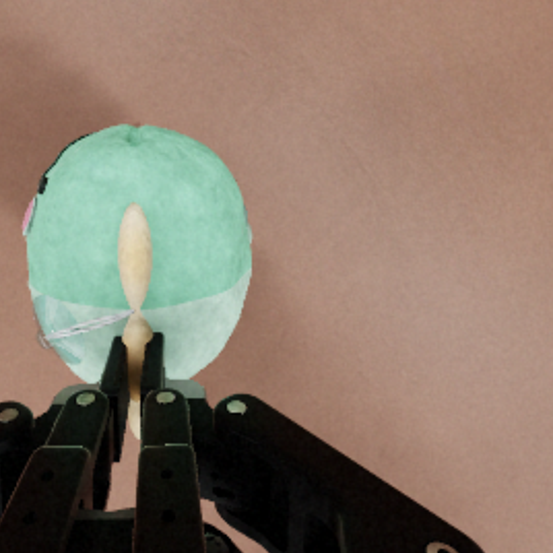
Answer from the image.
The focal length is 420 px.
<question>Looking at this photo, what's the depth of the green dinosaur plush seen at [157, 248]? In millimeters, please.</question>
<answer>approx. 147 mm</answer>
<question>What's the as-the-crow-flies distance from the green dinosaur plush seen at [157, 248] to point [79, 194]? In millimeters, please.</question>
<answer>approx. 35 mm</answer>
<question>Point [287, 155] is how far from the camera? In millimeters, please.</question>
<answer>approx. 327 mm</answer>
